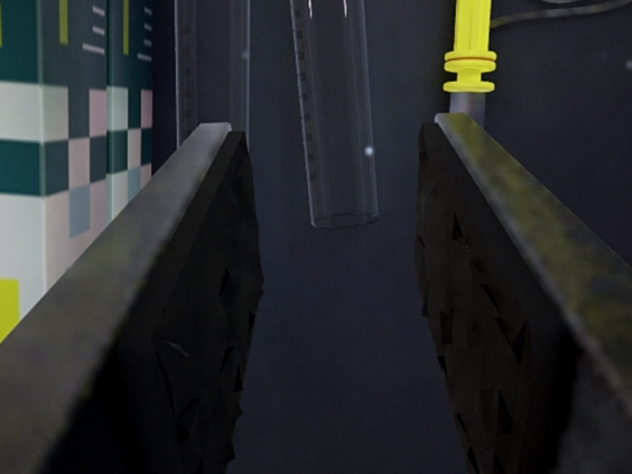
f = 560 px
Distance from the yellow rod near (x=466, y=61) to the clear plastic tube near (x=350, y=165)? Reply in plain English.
The distance separating the clear plastic tube near (x=350, y=165) and the yellow rod near (x=466, y=61) is roughly 40 millimeters.
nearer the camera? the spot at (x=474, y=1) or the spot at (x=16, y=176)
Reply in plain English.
Looking at the spot at (x=474, y=1) and the spot at (x=16, y=176), what sits nearer the lens is the spot at (x=16, y=176).
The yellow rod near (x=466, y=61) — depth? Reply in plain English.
The distance between the camera and the yellow rod near (x=466, y=61) comes out to 140 millimeters.
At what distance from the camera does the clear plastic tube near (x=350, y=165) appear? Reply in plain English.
The clear plastic tube near (x=350, y=165) is at a depth of 141 millimeters.
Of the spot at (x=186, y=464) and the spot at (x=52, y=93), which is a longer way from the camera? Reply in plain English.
Ranking the spot at (x=186, y=464) and the spot at (x=52, y=93) by depth, the farther comes out as the spot at (x=52, y=93).
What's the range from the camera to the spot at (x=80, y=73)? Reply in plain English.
Relative to the camera, the spot at (x=80, y=73) sits at a depth of 114 millimeters.
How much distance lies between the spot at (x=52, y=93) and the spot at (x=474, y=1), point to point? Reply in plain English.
Taking depth into account, the spot at (x=52, y=93) and the spot at (x=474, y=1) are 103 millimeters apart.
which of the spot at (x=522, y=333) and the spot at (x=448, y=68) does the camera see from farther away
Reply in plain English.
Of the spot at (x=522, y=333) and the spot at (x=448, y=68), the more distant from the viewpoint is the spot at (x=448, y=68).
